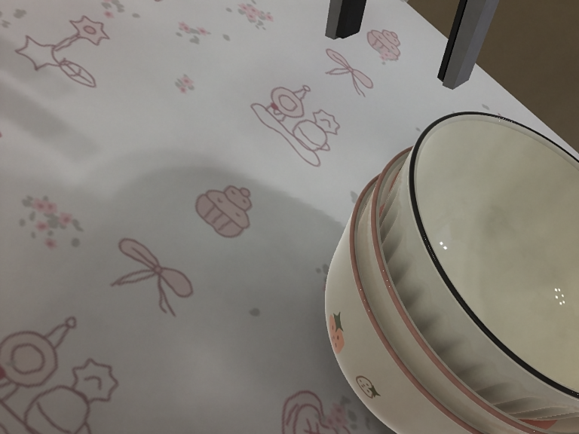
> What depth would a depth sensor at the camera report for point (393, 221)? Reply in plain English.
Point (393, 221) sits 0.273 metres from the camera.
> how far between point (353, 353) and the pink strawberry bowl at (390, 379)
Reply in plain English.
A string stretched from point (353, 353) to the pink strawberry bowl at (390, 379) would measure 0.019 metres.
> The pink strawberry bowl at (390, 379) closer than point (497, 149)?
yep
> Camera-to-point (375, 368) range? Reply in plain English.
Seen from the camera, point (375, 368) lies at a depth of 0.274 metres.
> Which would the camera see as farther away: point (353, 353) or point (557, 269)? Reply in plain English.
Between point (353, 353) and point (557, 269), the one lying at greater depth is point (557, 269).
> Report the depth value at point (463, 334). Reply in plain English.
From where the picture was taken, point (463, 334) is about 0.246 metres away.
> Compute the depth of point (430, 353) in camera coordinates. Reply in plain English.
In this image, the depth of point (430, 353) is roughly 0.251 metres.
